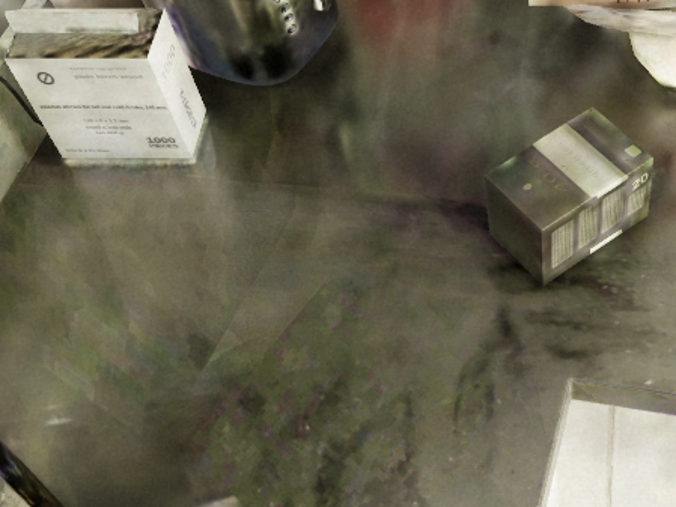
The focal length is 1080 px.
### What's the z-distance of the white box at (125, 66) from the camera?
The camera is 109.2 cm from the white box at (125, 66).

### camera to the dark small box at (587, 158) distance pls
Roughly 97.0 cm from the viewpoint.

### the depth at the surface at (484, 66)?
I'd say 119.3 cm.

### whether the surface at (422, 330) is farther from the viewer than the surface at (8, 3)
No

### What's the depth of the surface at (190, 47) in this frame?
It's about 123.2 cm away.

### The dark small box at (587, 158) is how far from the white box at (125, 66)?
Somewhere around 45.2 cm.

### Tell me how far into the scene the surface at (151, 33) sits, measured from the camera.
About 110.1 cm from the camera.

